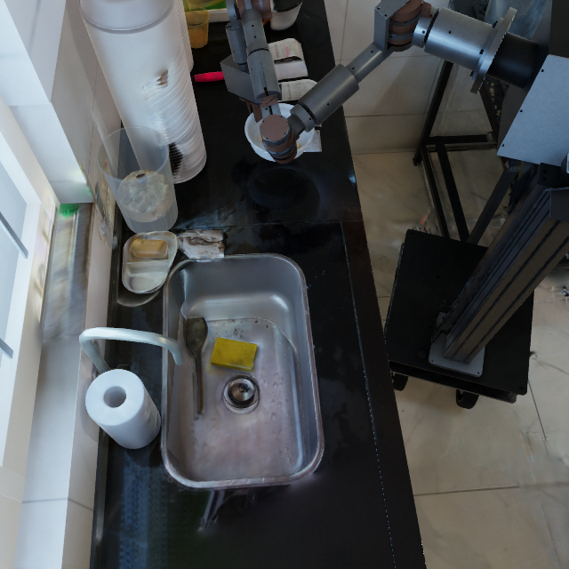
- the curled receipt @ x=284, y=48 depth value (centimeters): 177
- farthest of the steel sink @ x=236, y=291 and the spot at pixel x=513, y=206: steel sink @ x=236, y=291
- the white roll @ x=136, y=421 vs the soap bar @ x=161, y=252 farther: soap bar
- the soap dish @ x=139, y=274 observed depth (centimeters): 141
